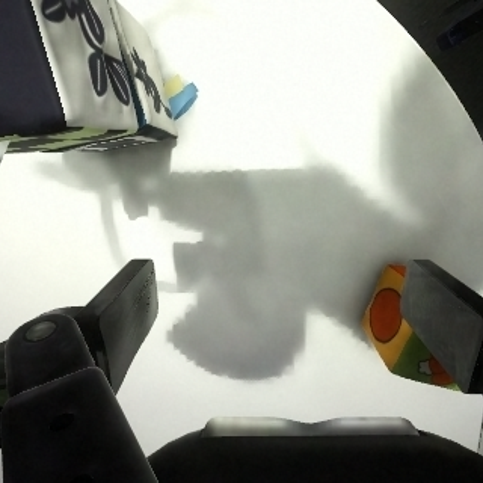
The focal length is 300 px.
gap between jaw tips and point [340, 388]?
It's 30.9 cm.

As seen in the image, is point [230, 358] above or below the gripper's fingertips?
In the image, point [230, 358] is below the gripper's fingertips.

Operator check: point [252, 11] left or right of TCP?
Left, I think.

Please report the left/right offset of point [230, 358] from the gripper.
3.8 cm to the left, more or less.

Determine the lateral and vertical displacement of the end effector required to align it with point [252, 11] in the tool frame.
It's 1.1 cm to the left and 14.0 cm up in the gripper's frame.

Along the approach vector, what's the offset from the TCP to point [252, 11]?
About 17.9 cm.

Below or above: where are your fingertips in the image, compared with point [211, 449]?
The fingertips appear above point [211, 449] in the image.

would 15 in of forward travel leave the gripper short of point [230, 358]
no

